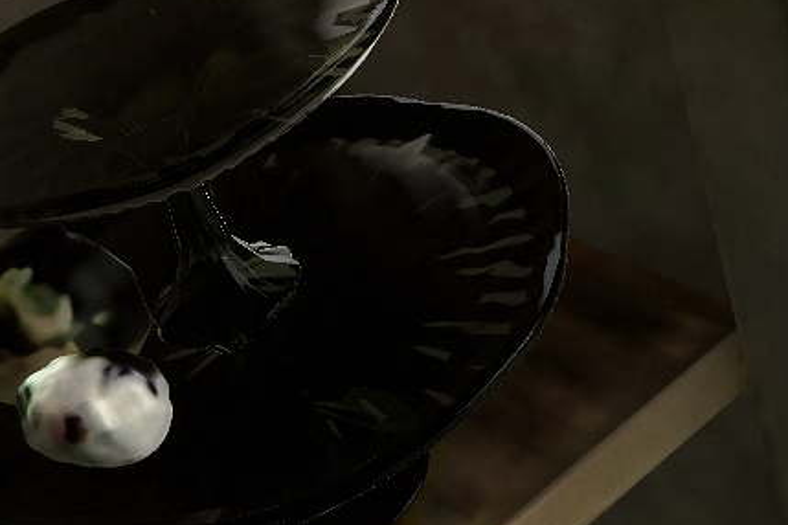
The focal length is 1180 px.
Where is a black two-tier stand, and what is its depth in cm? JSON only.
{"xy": [78, 68], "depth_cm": 49.6}
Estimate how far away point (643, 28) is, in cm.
52.2
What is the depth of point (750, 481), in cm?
66.1
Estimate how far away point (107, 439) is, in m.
0.438
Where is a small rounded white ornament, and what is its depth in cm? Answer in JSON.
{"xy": [136, 413], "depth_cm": 43.9}
